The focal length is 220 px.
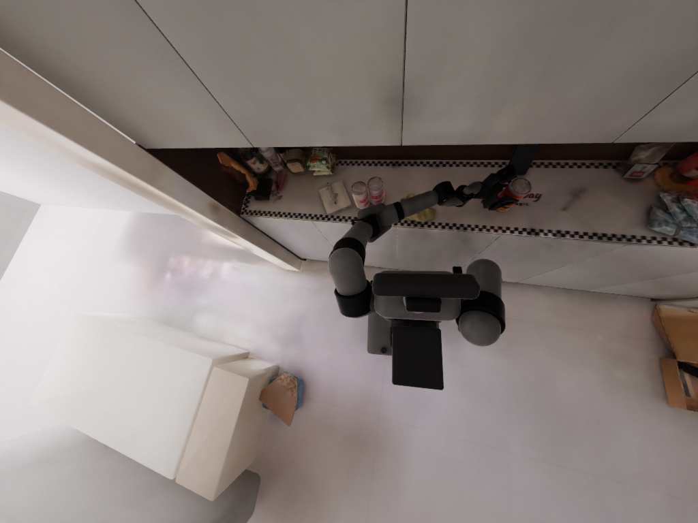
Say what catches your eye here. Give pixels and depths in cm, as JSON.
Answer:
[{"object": "white panel", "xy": [437, 258], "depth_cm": 127.7}, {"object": "black block", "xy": [264, 190], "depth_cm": 111.5}, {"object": "blue bag", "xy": [277, 395], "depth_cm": 150.8}, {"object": "translucent plastic packets", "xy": [675, 210], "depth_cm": 73.1}]

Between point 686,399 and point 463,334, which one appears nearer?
point 463,334

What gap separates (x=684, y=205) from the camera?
71.6cm

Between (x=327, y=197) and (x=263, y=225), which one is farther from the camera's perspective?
(x=263, y=225)

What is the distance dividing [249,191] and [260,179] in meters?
0.114

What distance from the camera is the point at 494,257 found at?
3.667 ft

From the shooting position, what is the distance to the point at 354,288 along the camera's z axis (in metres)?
0.521

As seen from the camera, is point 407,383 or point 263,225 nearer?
point 407,383

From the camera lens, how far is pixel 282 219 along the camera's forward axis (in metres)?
1.087

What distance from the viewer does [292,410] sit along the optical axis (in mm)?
1465

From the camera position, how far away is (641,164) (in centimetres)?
78.2

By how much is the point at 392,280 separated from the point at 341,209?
0.690 meters

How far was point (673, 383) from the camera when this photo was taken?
4.122 feet

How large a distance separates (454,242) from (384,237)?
321 mm

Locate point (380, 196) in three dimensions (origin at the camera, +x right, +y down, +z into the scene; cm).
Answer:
(12.9, -27.0, 92.2)

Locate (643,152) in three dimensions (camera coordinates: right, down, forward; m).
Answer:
(1.004, -0.371, 0.758)

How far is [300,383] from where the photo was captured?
64.52 inches

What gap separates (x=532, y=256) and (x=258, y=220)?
1.335m
